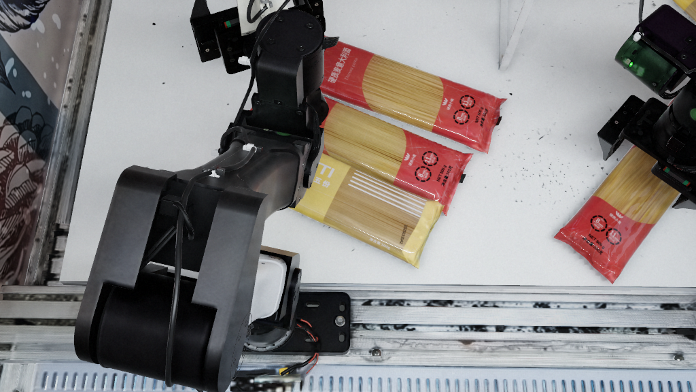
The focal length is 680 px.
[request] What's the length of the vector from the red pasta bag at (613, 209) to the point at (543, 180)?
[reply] 0.095 m
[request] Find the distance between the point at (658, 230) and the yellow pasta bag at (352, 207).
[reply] 0.387 m
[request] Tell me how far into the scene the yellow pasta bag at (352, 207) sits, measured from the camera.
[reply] 0.833 m
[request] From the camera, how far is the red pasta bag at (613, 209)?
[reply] 0.830 m
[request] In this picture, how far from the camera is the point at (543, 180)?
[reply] 0.881 m
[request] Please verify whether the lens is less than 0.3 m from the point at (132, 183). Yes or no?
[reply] no
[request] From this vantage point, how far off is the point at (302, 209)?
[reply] 0.840 m
